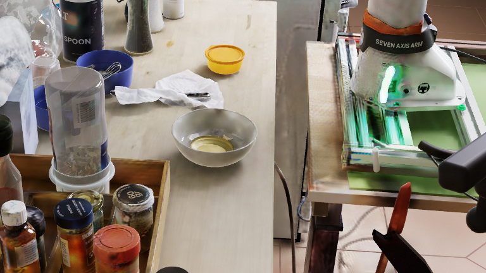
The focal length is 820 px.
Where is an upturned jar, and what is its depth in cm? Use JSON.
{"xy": [68, 91], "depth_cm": 109.8}
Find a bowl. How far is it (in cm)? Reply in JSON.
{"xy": [232, 128], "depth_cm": 140.5}
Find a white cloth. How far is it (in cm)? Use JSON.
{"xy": [186, 83], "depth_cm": 159.3}
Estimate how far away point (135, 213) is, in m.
1.097
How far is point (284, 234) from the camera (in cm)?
260.7
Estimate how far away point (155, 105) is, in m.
1.515
